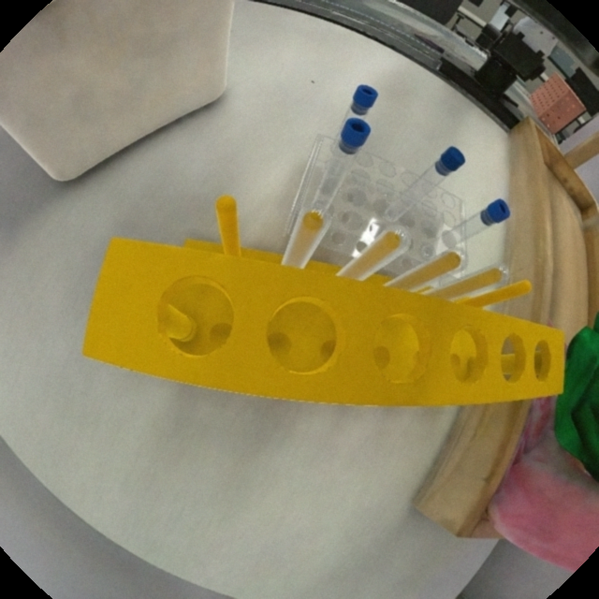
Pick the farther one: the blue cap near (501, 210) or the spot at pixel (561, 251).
spot at pixel (561, 251)
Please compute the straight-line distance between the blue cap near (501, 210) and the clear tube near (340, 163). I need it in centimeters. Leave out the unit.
9.6
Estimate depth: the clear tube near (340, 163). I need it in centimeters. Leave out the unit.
12.6
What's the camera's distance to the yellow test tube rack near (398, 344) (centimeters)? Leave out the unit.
16.4
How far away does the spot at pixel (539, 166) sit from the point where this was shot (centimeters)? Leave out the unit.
20.5
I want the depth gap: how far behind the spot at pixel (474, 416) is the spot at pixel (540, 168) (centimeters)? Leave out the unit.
4.2
